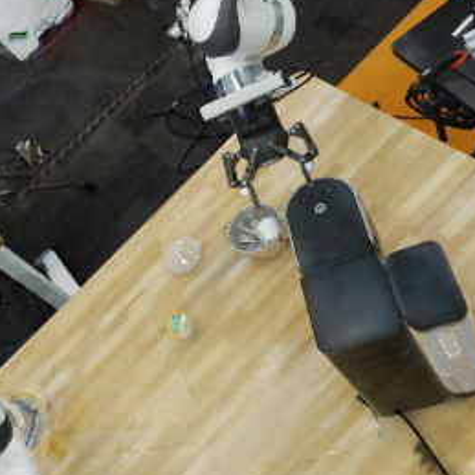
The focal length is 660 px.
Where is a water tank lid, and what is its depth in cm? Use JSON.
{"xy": [437, 285], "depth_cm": 87.3}
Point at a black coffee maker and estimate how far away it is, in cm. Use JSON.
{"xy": [398, 362], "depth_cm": 93.7}
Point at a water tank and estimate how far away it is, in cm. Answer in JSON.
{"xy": [455, 360], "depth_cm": 85.4}
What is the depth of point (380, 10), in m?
2.637
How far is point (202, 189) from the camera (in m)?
1.606
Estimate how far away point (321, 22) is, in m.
2.772
